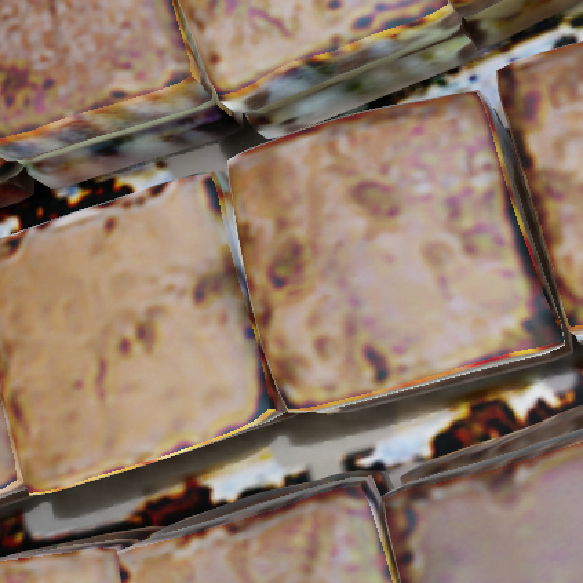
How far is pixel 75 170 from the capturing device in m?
0.340

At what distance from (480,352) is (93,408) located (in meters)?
0.085

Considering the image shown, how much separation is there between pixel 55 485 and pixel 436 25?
13.0 cm

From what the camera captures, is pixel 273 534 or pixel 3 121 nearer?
pixel 273 534

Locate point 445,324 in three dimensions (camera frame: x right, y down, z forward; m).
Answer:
(0.031, 0.007, 0.274)

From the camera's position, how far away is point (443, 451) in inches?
12.10

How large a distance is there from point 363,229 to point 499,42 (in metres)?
0.072

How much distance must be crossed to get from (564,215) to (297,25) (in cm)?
7.4

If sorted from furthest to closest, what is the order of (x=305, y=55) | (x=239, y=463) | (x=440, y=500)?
(x=239, y=463) > (x=305, y=55) > (x=440, y=500)

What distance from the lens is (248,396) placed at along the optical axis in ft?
0.956

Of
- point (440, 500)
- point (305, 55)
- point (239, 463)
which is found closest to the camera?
point (440, 500)

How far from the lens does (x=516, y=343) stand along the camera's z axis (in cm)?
27.1

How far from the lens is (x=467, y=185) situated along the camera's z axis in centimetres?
27.4

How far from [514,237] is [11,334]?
0.374 ft

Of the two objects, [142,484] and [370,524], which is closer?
[370,524]

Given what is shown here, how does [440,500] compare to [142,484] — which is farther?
[142,484]

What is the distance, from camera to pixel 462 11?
296 millimetres

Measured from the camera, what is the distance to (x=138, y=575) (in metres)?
0.287

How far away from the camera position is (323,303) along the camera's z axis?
279 millimetres

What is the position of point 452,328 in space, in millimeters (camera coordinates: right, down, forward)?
(32, 7, 273)

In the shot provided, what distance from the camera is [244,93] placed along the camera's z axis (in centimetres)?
29.8

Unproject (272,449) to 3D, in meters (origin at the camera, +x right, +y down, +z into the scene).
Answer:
(-0.005, 0.037, 0.320)

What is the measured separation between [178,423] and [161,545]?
0.084ft
